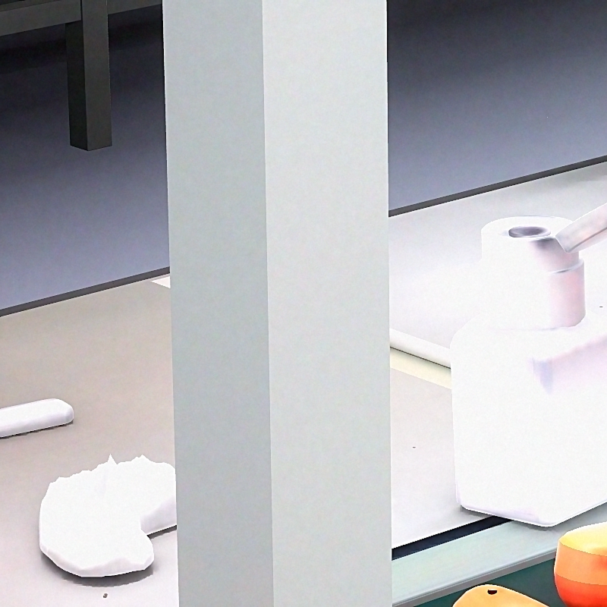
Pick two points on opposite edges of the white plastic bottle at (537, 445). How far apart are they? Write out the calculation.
Real size ≈ 8.4 cm
Opposite edges: (533, 329), (541, 526)
Size in pixels = √((541 − 533)² + (526 − 329)²) = 197 px
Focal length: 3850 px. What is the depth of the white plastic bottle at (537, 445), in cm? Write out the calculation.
Distance from the camera = focal length × real size / size in pixels = 3850 × 8.4 / 197 = 164.2 cm
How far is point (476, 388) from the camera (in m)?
1.62
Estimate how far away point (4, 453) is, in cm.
172.3
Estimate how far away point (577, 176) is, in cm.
215.1
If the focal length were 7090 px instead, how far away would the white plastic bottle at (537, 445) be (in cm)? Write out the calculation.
Distance from the camera = focal length × real size / size in pixels = 7090 × 8.4 / 197 = 302.3 cm
